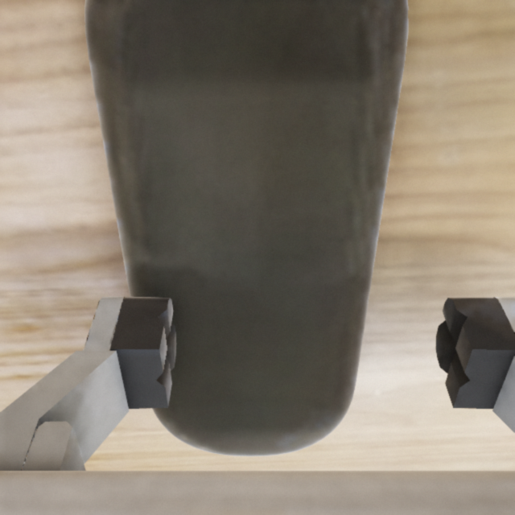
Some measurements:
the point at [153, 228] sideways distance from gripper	34 mm to the left
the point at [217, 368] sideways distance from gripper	22 mm to the left
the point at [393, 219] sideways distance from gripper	28 mm to the right
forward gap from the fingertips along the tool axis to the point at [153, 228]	12 mm
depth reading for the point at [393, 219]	171 mm
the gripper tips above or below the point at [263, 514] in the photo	above
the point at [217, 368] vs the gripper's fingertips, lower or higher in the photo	lower
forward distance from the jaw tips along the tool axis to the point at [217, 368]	11 mm
